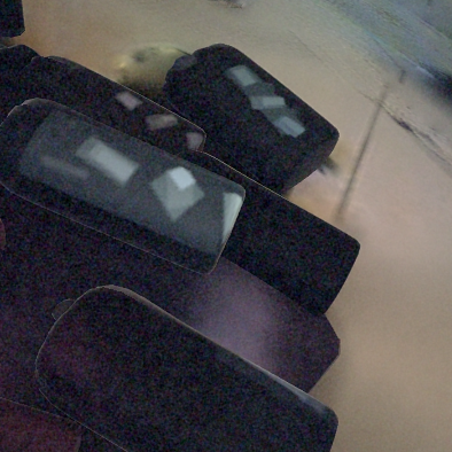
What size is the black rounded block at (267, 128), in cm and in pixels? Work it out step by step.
Actual span ≈ 15.5 cm
Endpoints: (181, 55), (315, 169)
Span in pixels = sqrt((315 - 181)^2 + (169 - 55)^2) = 176 px
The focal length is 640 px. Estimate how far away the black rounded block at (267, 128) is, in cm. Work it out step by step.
Depth = focal length * actual span / span in pixels = 640 * 15.5 / 176 = 56.4 cm
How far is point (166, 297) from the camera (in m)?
0.416
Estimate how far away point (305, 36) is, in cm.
73.2
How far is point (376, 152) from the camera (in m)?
0.641
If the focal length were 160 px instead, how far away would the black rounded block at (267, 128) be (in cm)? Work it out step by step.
Depth = focal length * actual span / span in pixels = 160 * 15.5 / 176 = 14.1 cm
